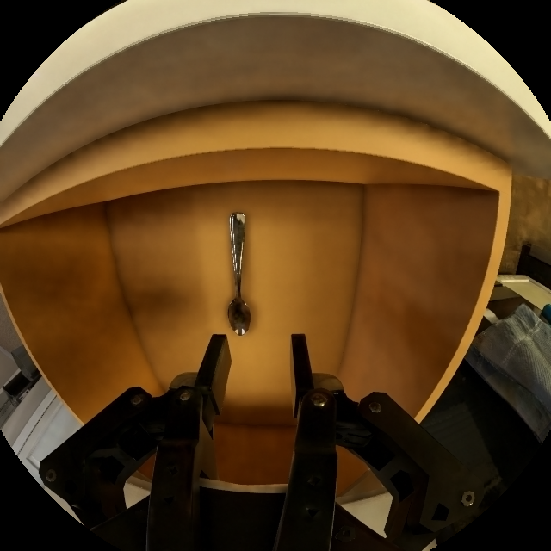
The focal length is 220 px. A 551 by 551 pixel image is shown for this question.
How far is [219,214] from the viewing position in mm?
247

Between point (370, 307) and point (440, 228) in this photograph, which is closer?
point (440, 228)

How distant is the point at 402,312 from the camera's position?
163mm

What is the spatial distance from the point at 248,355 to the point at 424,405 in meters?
0.265

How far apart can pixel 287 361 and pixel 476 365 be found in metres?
0.332

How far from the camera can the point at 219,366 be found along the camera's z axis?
3.49 inches

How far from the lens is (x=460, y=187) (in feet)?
0.286

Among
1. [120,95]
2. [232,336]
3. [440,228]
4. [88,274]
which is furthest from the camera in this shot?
[232,336]

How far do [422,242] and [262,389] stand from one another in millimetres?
353

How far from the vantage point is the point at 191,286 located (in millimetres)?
282

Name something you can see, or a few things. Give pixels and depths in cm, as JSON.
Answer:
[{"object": "spoon", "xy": [237, 307], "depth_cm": 28.6}]

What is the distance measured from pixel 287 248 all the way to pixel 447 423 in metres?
0.322

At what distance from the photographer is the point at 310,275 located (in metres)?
0.277

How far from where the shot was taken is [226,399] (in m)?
0.376

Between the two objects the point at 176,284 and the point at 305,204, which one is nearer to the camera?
the point at 305,204

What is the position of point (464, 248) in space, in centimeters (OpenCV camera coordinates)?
(10.9, -1.6, 9.1)

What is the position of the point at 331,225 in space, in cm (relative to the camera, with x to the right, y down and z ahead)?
(6.8, -6.0, 25.3)

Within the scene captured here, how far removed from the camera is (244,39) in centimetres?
2.2
